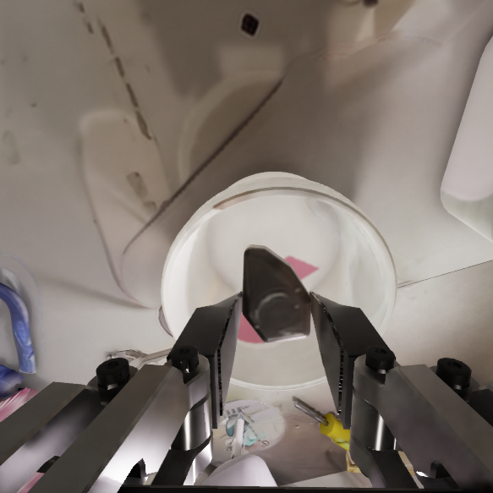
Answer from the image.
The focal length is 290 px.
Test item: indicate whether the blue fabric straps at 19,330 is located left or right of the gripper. In the photo, the blue fabric straps at 19,330 is found to the left of the gripper.
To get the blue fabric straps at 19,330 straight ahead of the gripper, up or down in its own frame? In the gripper's frame, the vertical direction toward the blue fabric straps at 19,330 is down.
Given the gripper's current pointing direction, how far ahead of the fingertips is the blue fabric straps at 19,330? Moving straight along its axis, the tool tip reaches the level of the blue fabric straps at 19,330 after 2.4in.
